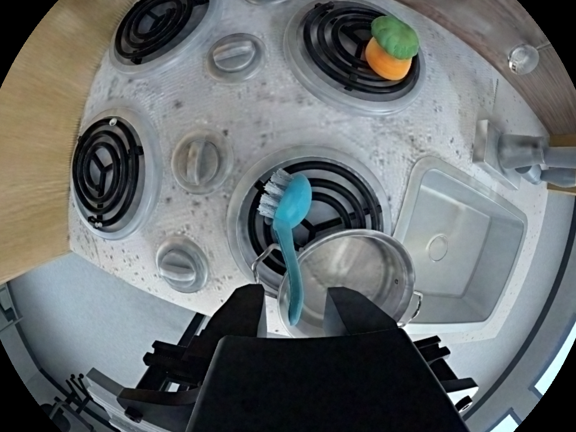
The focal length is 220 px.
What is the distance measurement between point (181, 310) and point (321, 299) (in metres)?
0.945

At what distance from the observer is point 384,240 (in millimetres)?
128

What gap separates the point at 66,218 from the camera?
0.166 m

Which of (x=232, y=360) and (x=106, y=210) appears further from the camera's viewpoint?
(x=106, y=210)

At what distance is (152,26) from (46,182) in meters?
0.198

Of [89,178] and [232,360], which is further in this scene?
[89,178]

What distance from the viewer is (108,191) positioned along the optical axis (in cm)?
14.6

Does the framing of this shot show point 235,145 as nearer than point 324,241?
No

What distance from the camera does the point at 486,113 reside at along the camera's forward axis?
0.508ft

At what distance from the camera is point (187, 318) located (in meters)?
0.864

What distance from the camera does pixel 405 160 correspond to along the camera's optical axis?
6.50 inches

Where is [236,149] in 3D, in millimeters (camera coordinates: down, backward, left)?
(-53, -162, 41)

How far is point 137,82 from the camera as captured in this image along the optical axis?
147 millimetres

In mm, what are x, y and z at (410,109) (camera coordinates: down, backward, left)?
(-96, -157, -111)

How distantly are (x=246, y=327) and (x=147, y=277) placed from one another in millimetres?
178

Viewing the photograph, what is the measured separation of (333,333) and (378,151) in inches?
5.76

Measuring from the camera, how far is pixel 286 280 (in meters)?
0.129

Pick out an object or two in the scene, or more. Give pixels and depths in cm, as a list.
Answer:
- green orange toy [391,64]: 11.4 cm
- teal brush [291,191]: 11.2 cm
- hob knob [172,266]: 16.6 cm
